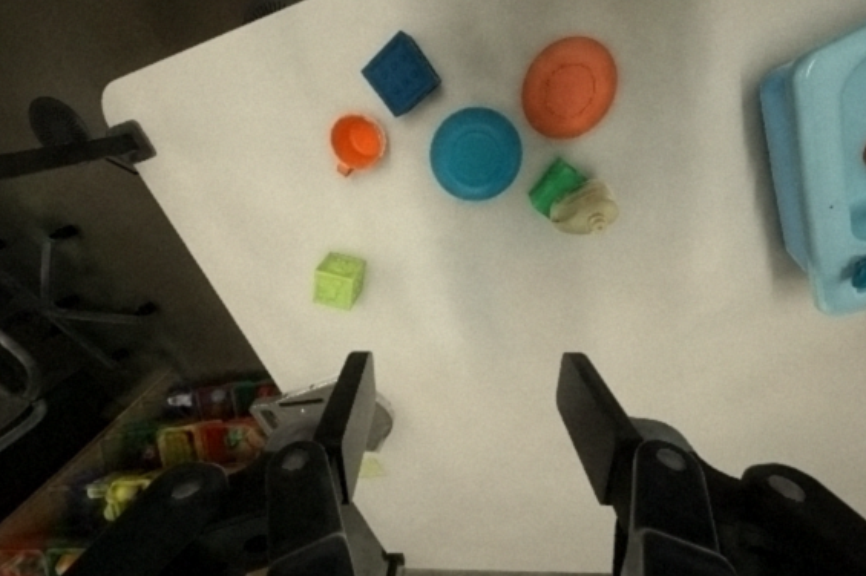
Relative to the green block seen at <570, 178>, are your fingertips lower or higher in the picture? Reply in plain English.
In the picture, the fingertips appear lower than the green block seen at <570, 178>.
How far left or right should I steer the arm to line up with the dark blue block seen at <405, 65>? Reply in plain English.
Roughly 42 mm left for the dark blue block seen at <405, 65>.
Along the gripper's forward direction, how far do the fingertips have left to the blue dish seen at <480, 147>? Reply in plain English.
301 mm forward.
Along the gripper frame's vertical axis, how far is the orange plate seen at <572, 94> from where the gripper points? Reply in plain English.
That's 113 mm up, gripper frame.
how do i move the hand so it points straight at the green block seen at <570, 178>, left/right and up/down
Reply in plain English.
Just 130 mm right and 30 mm up.
